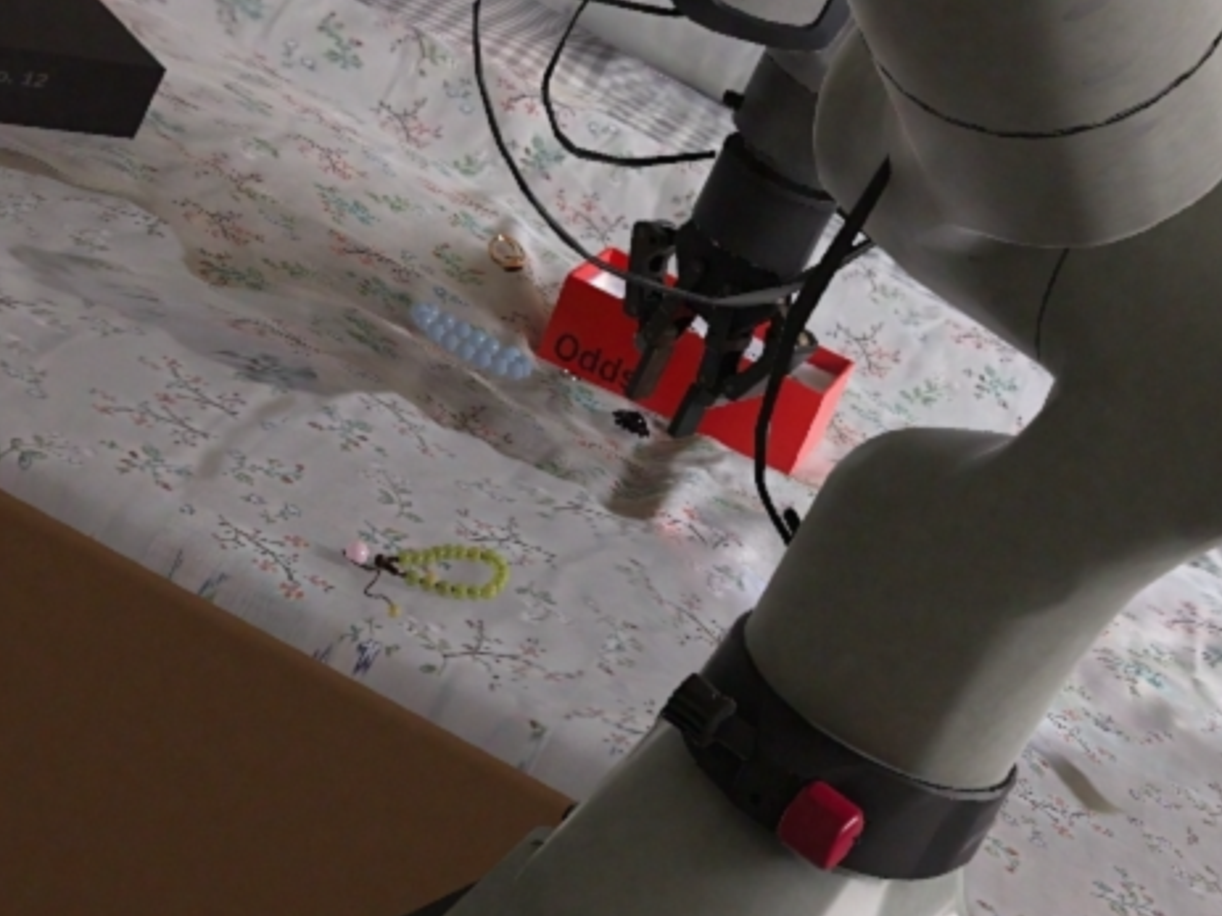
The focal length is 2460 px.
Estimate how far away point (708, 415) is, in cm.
154.2
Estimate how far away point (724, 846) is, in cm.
84.0
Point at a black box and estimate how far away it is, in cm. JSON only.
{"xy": [38, 77], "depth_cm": 147.7}
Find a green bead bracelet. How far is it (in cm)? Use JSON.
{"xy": [415, 558], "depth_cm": 118.3}
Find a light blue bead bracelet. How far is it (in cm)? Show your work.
Location: (508, 360)
Endpoints: (412, 313), (527, 374)
Span in pixels = √((527 - 412)² + (374 - 313)²) = 130 px
Actual span ≈ 7.9 cm
Depth = focal length × actual span / span in pixels = 2460 × 7.9 / 130 = 149.5 cm
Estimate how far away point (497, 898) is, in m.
0.911
